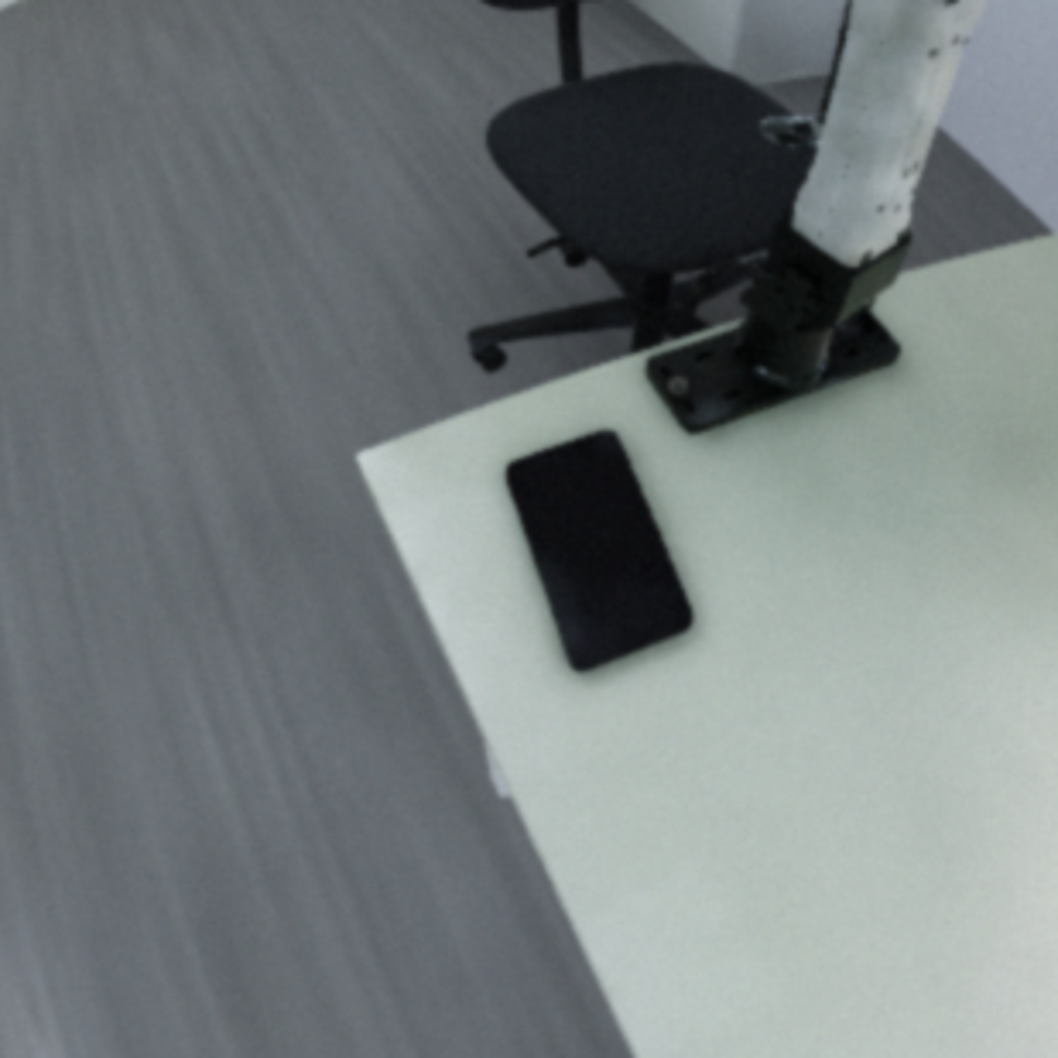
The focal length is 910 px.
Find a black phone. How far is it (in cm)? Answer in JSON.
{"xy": [607, 583], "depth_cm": 55.3}
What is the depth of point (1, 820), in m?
1.286
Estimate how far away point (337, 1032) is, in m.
1.139
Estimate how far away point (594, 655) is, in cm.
53.5
